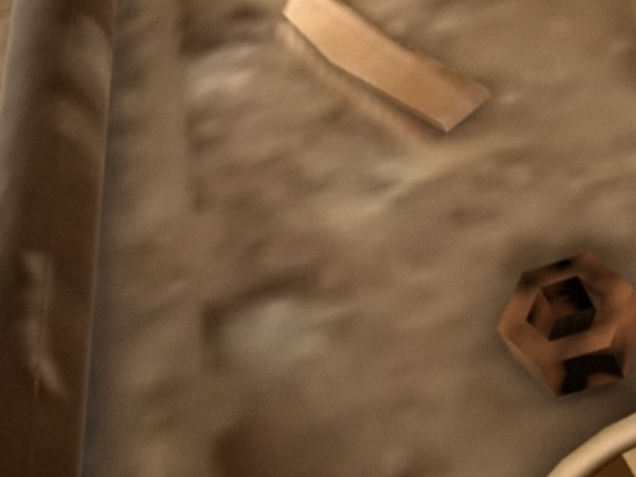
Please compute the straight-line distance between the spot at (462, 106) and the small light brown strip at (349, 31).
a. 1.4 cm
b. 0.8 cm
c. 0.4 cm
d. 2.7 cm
d
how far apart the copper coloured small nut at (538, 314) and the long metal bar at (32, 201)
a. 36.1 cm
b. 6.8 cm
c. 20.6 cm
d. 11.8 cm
b
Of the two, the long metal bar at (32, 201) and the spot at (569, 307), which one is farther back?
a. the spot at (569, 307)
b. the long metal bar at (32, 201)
b
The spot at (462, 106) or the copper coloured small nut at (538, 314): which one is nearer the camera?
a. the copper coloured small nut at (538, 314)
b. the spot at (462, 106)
a
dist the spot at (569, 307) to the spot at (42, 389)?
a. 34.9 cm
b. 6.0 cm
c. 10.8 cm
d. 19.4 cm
b
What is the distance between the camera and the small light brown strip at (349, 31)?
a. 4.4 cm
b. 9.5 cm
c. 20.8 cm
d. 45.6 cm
c
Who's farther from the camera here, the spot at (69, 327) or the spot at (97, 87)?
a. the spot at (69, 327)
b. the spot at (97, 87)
b
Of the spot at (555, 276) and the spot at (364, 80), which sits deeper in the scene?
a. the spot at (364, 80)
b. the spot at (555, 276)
a
